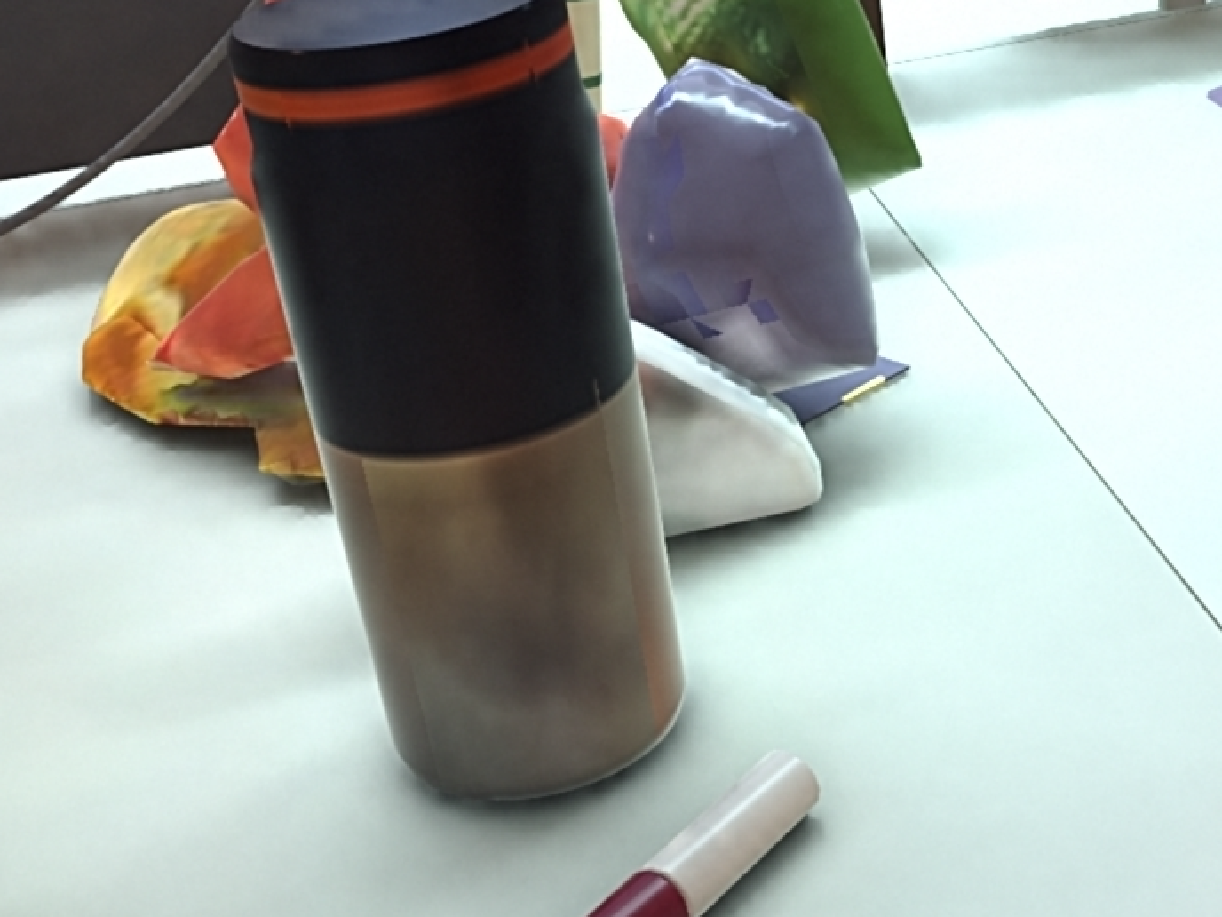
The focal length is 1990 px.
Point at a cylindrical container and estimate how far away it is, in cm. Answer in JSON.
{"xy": [416, 407], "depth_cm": 41.0}
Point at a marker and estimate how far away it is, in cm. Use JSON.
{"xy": [690, 864], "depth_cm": 40.9}
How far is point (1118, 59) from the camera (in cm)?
91.8
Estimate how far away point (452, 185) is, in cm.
39.0
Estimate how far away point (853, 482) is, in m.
0.580
